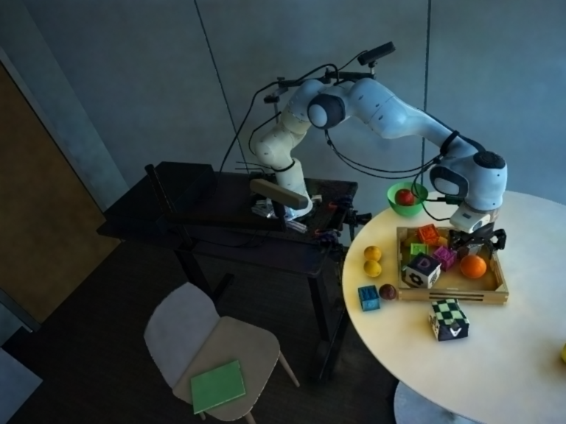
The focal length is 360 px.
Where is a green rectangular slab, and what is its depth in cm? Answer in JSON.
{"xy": [218, 383], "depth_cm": 171.8}
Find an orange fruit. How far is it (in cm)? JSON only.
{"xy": [477, 266], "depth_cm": 111.1}
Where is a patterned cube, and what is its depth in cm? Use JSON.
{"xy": [451, 319], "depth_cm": 98.0}
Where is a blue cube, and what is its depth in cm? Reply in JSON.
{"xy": [365, 294], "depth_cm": 112.8}
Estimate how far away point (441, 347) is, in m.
1.012
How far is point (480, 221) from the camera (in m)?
0.936
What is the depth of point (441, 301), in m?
1.029
